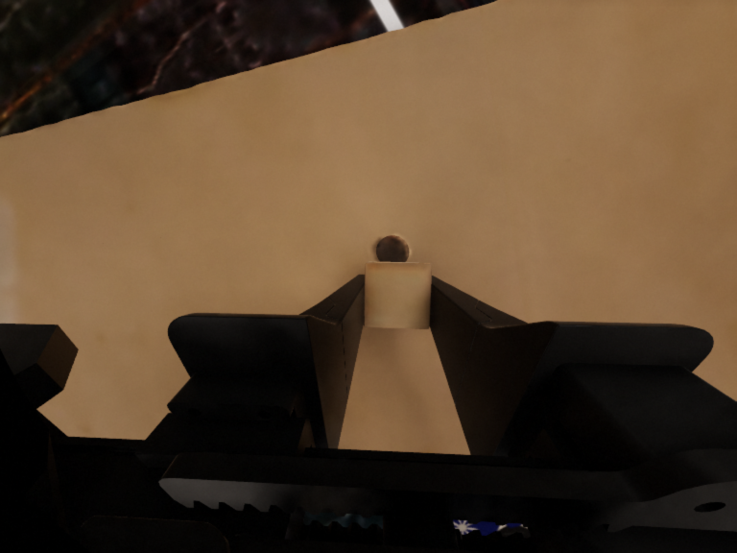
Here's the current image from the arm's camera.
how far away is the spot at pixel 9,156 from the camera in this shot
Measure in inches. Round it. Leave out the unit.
6
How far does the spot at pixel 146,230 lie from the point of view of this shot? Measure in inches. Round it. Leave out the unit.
6
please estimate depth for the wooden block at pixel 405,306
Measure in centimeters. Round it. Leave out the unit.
10
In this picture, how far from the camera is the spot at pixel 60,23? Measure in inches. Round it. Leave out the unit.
6
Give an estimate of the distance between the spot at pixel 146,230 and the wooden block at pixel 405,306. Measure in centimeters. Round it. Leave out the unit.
18
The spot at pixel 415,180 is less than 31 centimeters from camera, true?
Yes.
